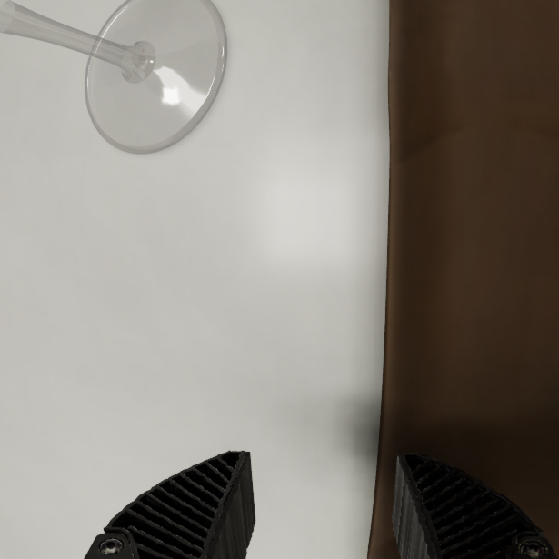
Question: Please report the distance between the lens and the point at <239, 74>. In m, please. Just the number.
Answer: 0.169

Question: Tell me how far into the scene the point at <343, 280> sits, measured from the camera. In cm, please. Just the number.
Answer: 16.6

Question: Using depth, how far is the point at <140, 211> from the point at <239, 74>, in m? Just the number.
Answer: 0.068

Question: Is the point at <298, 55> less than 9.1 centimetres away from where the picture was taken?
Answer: No.

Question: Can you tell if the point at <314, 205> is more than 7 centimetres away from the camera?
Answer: Yes.

